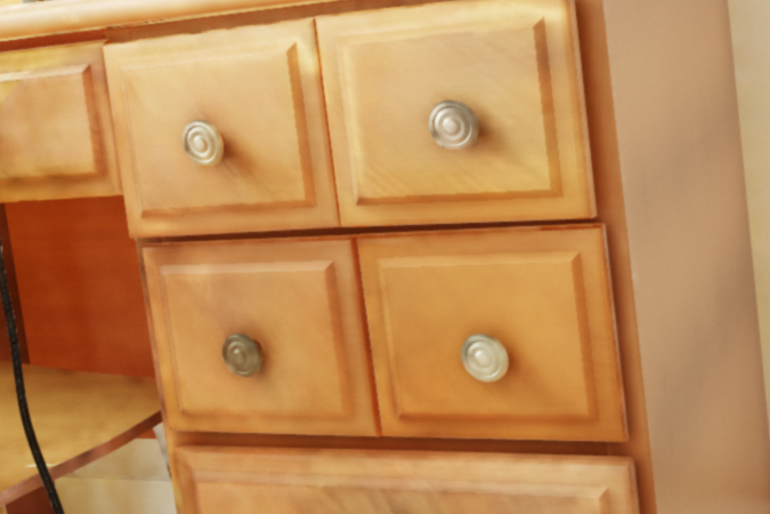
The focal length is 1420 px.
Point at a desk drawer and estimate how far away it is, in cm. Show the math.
Location: (367, 111)
Opposite edges: (337, 13), (360, 226)
Apparent size = √((360 − 337)² + (226 − 13)²) = 214 px
Actual size ≈ 14.3 cm
Depth = focal length × actual size ÷ apparent size = 1420 × 14.3 ÷ 214 = 94.9 cm
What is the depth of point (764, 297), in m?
1.411
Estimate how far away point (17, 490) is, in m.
1.083
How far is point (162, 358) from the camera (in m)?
1.064
